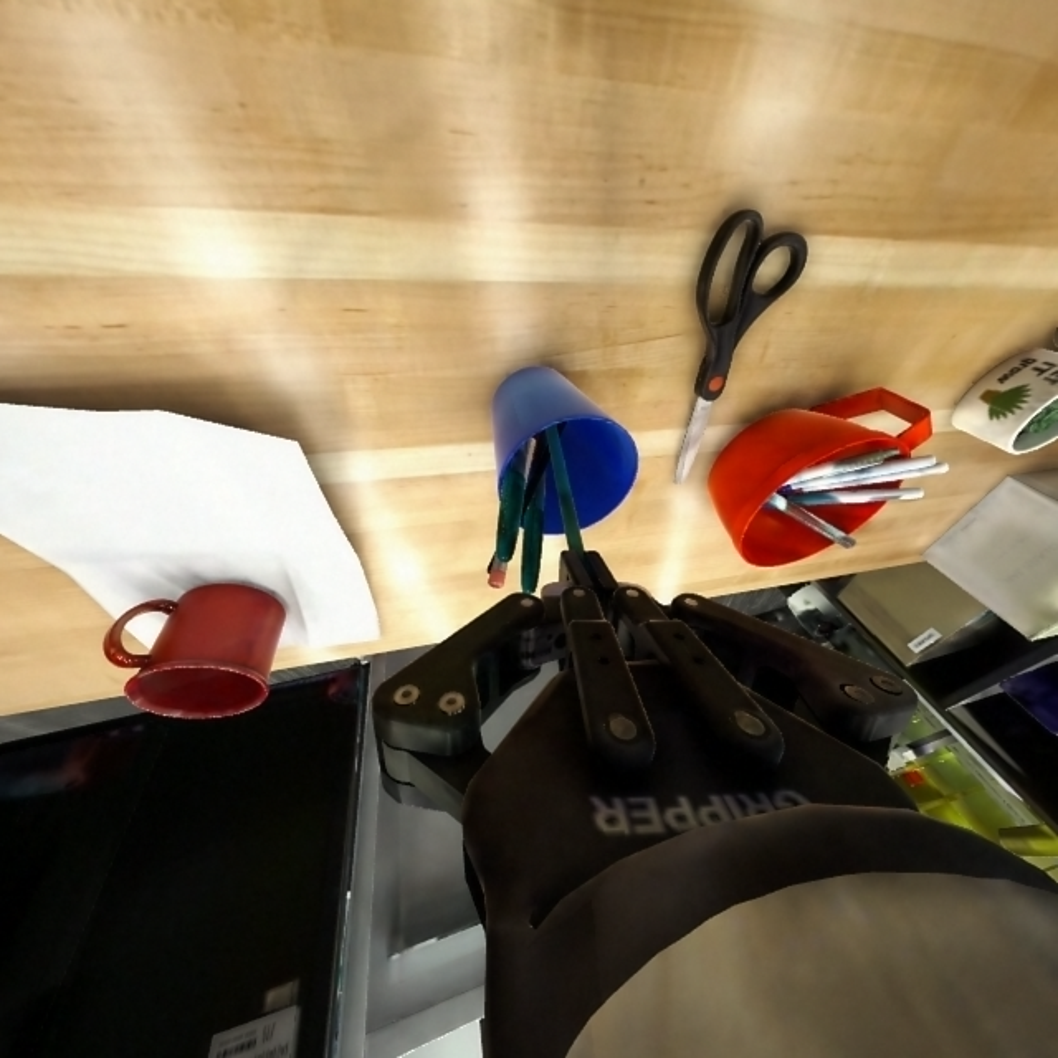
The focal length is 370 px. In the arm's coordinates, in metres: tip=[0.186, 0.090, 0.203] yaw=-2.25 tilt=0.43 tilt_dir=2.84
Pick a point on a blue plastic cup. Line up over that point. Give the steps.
Blue plastic cup: pixel (594, 491)
Where the gripper would land: (516, 421)
Error right in the image ~ 0.040 m
Error up in the image ~ -0.016 m
Image right, in the arm's axes = (cos(yaw), sin(yaw)) = (cos(-2.25), sin(-2.25)) = (-0.628, -0.778)
Image up, in the arm's axes = (-sin(yaw), cos(yaw)) = (0.778, -0.628)
Move = error right * image right + error up * image up = 0.040 * (-0.628, -0.778) + (-0.016) * (0.778, -0.628) = (-0.038, -0.021) m
Goal = tip + move = (0.186, 0.090) + (-0.038, -0.021) = (0.148, 0.069) m
Length of the move = sqrt((-0.038)**2 + (-0.021)**2) = 0.043 m
Lined up to begin with (within 0.02 m)? 0.043 >= 0.02, so no
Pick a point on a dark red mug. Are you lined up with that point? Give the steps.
Dark red mug: pixel (184, 673)
Where the gripper would land: (516, 421)
Error right in the image ~ -0.293 m
Error up in the image ~ -0.196 m
Image right, in the arm's axes = (cos(yaw), sin(yaw)) = (cos(-2.25), sin(-2.25)) = (-0.628, -0.778)
Image up, in the arm's axes = (-sin(yaw), cos(yaw)) = (0.778, -0.628)
Move = error right * image right + error up * image up = -0.293 * (-0.628, -0.778) + (-0.196) * (0.778, -0.628) = (0.032, 0.351) m
Goal = tip + move = (0.186, 0.090) + (0.032, 0.351) = (0.218, 0.441) m
Length of the move = sqrt(0.032**2 + 0.351**2) = 0.352 m
Lined up (within 0.02 m)? 0.352 >= 0.02, so no
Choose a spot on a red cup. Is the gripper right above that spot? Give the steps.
Red cup: pixel (767, 534)
Where the gripper would land: (516, 421)
Error right in the image ~ 0.255 m
Error up in the image ~ -0.114 m
Image right, in the arm's axes = (cos(yaw), sin(yaw)) = (cos(-2.25), sin(-2.25)) = (-0.628, -0.778)
Image up, in the arm's axes = (-sin(yaw), cos(yaw)) = (0.778, -0.628)
Move = error right * image right + error up * image up = 0.255 * (-0.628, -0.778) + (-0.114) * (0.778, -0.628) = (-0.249, -0.127) m
Goal = tip + move = (0.186, 0.090) + (-0.249, -0.127) = (-0.063, -0.037) m
Length of the move = sqrt((-0.249)**2 + (-0.127)**2) = 0.280 m
Lined up (within 0.02 m)? 0.280 >= 0.02, so no
